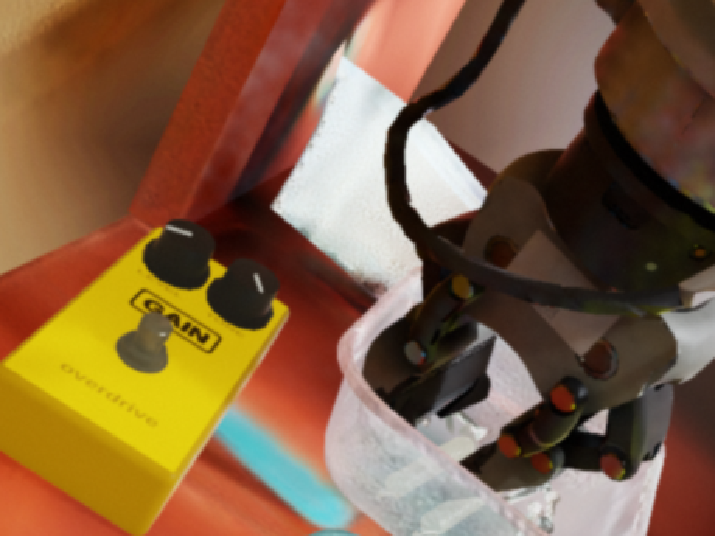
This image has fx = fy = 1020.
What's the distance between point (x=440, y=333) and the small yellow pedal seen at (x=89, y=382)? 4.3 inches
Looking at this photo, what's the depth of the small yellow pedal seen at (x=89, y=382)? 11.3 inches
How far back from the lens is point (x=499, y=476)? 13.1 inches
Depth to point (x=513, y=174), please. 11.4 inches
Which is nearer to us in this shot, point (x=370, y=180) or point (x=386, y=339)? point (x=386, y=339)
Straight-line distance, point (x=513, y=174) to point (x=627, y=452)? 3.4 inches
